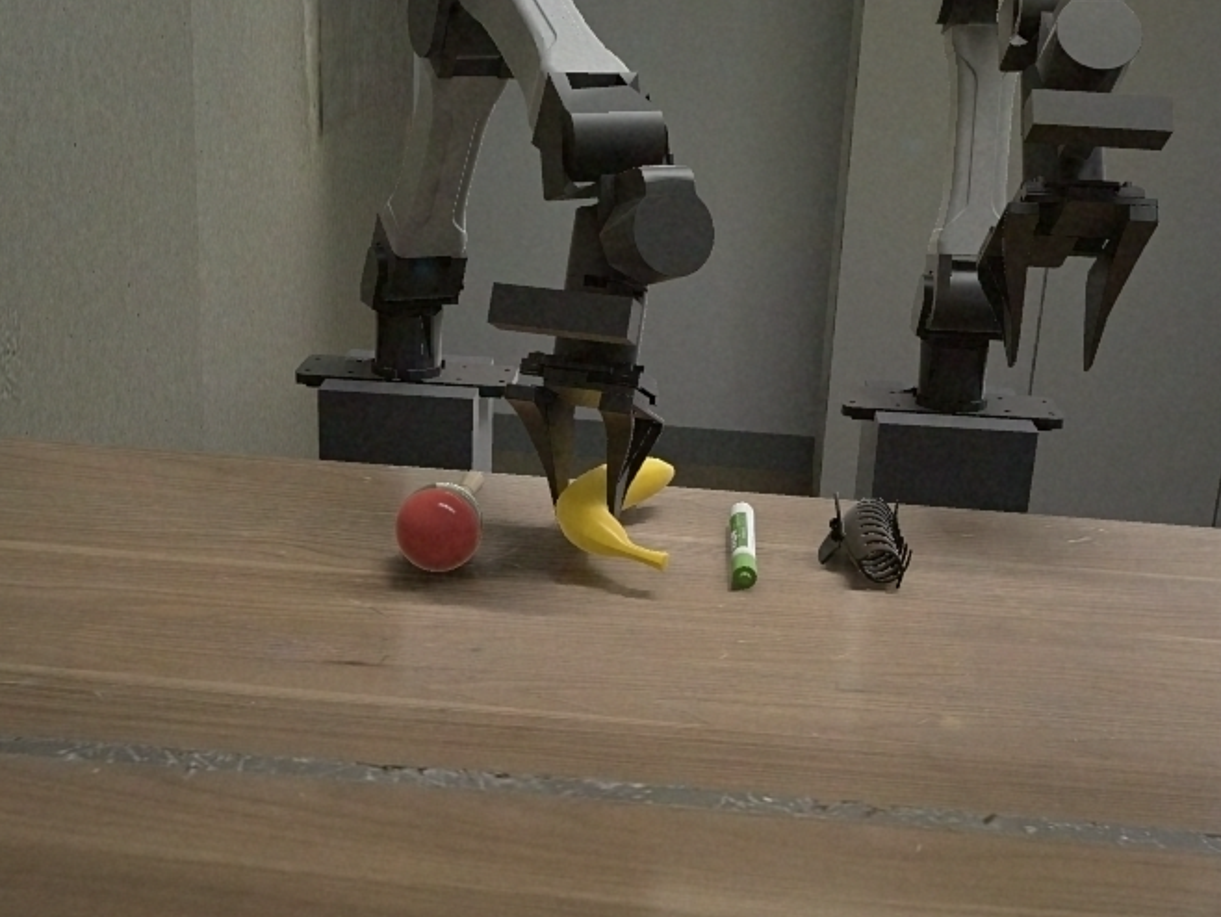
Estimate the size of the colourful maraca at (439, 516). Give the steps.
Physical span: about 5.8 cm
Opposite edges: (439, 483), (439, 571)
Span in pixels = 571 - 483 = 88 px
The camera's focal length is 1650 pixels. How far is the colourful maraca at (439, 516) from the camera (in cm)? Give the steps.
Distance from the camera = focal length * physical span / span in pixels = 1650 * 5.8 / 88 = 108.8 cm
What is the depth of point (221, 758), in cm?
84.8
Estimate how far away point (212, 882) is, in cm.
74.3
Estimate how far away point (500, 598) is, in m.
1.05
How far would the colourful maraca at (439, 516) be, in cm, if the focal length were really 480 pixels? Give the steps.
Distance from the camera = focal length * physical span / span in pixels = 480 * 5.8 / 88 = 31.6 cm
